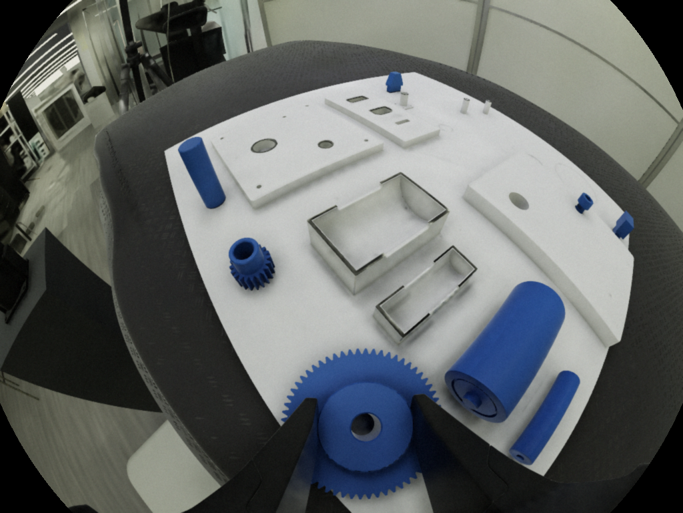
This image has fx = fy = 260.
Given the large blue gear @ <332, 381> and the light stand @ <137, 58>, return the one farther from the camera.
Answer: The light stand.
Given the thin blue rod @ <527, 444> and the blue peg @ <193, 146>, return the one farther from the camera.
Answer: The blue peg.
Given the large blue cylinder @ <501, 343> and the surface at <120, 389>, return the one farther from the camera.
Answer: The surface at <120, 389>.
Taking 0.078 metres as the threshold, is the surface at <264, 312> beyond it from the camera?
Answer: Yep
